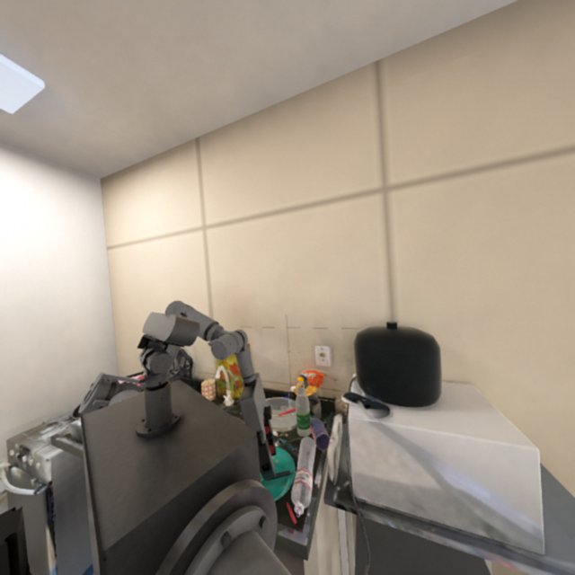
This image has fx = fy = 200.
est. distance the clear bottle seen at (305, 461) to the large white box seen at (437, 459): 0.415 m.
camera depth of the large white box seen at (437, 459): 0.584 m.
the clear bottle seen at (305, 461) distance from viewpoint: 0.709 m.
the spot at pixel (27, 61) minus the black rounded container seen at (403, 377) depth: 0.149 m.
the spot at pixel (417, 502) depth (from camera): 0.606 m.
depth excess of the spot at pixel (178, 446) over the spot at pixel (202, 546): 0.092 m.
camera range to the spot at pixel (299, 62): 0.902 m.
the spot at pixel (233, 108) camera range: 1.108 m.
